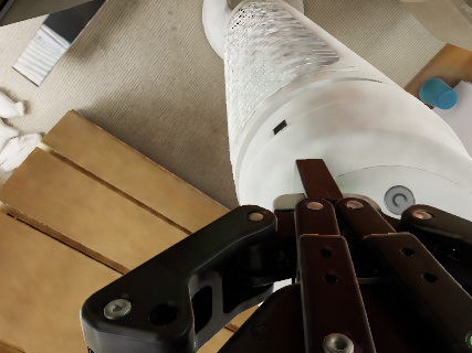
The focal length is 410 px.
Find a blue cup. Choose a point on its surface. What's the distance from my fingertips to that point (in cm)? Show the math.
Where the fingertips would meet: pixel (306, 180), depth ≈ 16.9 cm
Blue cup: pixel (434, 89), depth ≈ 107.8 cm
Ahead = object depth - fingertip depth = 107.8 - 16.9 = 90.9 cm
Right of the fingertips ≈ 46.6 cm
Down from the fingertips ≈ -21.7 cm
Total distance = sqrt(ahead^2 + right^2 + down^2) = sqrt(90.9^2 + 46.6^2 + (-21.7)^2) = 104.4 cm
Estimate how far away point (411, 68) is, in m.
1.120
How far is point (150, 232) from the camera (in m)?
0.867
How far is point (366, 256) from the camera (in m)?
0.103
